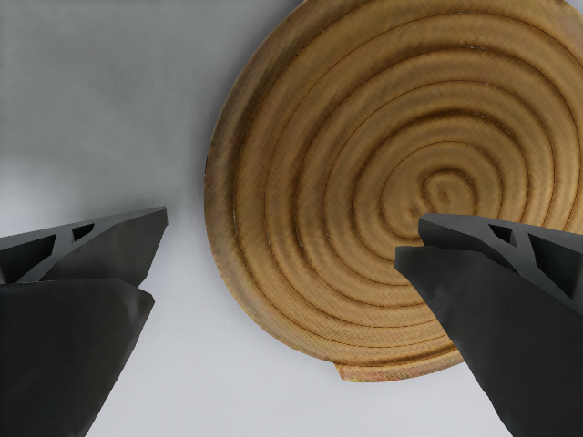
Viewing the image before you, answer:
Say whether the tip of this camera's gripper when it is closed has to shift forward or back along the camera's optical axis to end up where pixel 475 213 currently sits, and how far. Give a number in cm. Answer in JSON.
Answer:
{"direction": "forward", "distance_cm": 2.3}

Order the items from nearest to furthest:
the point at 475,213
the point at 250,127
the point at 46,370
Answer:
1. the point at 46,370
2. the point at 250,127
3. the point at 475,213

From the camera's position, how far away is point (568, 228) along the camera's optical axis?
133 millimetres

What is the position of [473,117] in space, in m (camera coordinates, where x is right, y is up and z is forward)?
(0.045, 0.025, 0.113)

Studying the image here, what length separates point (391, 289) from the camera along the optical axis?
0.430 ft

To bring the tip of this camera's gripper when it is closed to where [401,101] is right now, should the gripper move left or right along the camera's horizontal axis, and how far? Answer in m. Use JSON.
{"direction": "right", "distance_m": 0.027}

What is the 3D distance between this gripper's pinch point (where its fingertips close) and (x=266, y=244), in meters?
0.017

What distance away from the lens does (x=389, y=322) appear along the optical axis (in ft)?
0.447

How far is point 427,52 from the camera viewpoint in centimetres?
10.5

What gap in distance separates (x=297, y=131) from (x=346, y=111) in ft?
0.041

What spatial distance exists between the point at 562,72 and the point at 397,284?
6.8cm

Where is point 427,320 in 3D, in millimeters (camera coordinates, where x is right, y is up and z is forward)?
(41, -31, 138)

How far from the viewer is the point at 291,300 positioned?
0.127m

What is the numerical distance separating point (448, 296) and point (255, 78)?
2.38 inches

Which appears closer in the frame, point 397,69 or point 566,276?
point 566,276

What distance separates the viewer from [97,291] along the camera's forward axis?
69mm

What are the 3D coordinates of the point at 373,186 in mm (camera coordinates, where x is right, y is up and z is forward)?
(21, 8, 117)

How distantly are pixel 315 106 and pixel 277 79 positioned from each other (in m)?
0.011

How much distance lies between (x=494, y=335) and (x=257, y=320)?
0.076 m

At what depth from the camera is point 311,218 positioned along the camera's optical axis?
0.385 ft

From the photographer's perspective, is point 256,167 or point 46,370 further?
point 256,167

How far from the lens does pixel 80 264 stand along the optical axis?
0.069 m

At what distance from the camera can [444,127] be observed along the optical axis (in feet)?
0.371

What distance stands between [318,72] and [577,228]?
91mm

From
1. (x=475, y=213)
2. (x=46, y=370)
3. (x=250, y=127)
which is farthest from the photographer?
(x=475, y=213)

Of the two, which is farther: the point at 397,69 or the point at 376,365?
the point at 376,365

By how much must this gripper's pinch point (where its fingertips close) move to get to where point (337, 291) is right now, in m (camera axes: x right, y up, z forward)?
(0.014, -0.015, 0.026)
